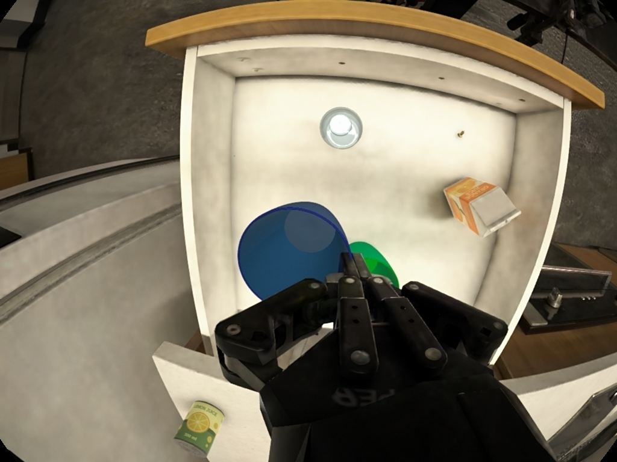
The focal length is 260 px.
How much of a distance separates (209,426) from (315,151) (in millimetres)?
345

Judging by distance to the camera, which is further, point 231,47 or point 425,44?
point 231,47

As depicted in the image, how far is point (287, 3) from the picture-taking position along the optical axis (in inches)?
5.41

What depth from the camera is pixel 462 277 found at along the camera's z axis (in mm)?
314

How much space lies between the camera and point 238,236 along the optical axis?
1.124ft

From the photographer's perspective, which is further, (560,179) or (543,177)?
(543,177)

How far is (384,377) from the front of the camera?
0.070 meters

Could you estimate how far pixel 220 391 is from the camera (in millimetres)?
228

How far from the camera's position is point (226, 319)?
0.297 feet

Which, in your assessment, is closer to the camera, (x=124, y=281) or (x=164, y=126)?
(x=124, y=281)

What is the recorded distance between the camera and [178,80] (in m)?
0.945

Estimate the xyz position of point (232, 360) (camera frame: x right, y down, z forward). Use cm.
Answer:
(-2.8, 4.7, 8.3)

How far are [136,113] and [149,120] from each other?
110mm

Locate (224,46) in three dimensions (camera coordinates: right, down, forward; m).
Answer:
(-0.076, -0.166, 0.181)

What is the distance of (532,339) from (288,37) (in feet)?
1.794

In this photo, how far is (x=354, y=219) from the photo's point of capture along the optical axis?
31.2 cm

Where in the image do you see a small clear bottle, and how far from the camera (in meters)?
[344,133], 0.172 meters

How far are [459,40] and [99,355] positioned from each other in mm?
480
